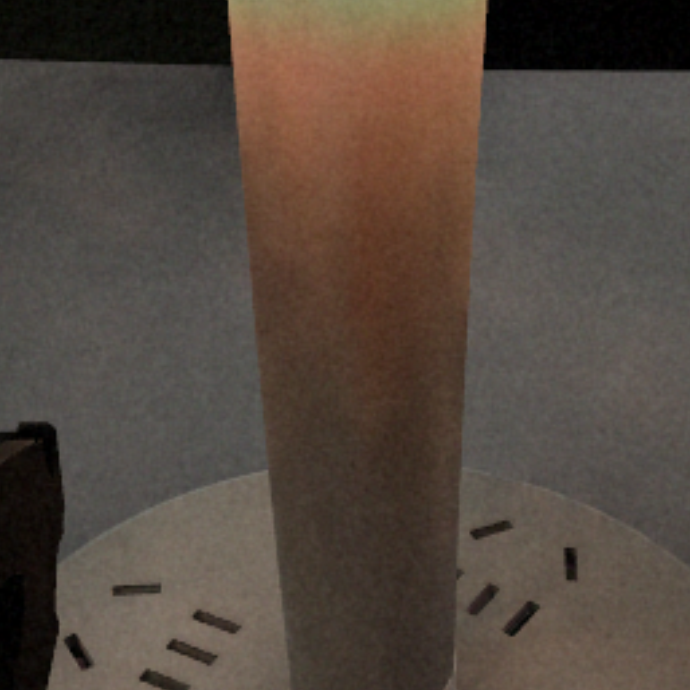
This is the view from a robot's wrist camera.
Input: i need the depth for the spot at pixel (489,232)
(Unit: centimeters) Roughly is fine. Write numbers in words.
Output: thirty-four centimetres
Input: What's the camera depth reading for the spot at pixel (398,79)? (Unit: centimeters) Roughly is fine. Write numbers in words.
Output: ten centimetres
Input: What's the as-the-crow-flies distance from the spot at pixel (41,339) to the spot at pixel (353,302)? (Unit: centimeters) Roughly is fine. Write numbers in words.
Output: twenty centimetres
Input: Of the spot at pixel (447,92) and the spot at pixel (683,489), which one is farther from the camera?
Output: the spot at pixel (683,489)
